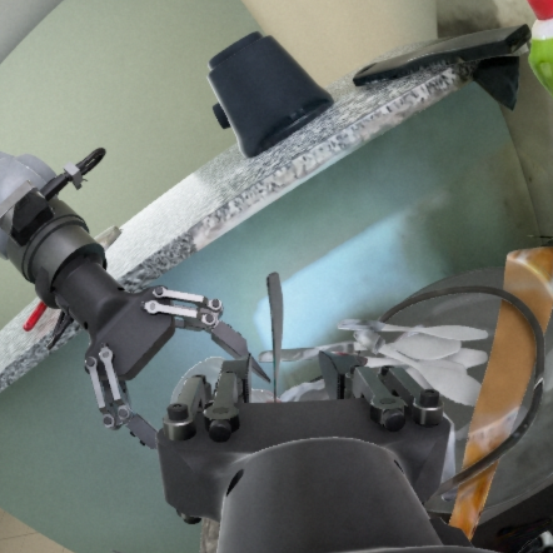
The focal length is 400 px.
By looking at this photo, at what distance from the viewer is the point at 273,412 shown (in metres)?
0.129

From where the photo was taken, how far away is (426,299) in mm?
371

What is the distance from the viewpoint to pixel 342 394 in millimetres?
171

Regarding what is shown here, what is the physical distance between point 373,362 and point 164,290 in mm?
193

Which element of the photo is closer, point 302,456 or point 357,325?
point 302,456

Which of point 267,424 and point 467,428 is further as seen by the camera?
point 467,428

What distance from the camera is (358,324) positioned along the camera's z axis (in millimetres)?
385

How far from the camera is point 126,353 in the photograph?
285 millimetres

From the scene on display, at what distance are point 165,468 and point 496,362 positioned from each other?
0.843ft

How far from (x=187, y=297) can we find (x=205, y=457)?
212mm

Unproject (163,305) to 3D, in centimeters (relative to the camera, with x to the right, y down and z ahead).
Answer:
(-8.7, 2.3, 29.8)

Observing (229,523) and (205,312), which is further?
(205,312)

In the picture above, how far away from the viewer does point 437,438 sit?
0.105 meters

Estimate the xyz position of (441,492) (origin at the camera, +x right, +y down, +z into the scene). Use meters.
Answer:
(0.104, 0.134, 0.210)

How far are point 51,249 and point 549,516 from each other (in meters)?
0.476

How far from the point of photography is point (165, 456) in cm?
10.5

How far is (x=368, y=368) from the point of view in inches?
5.93
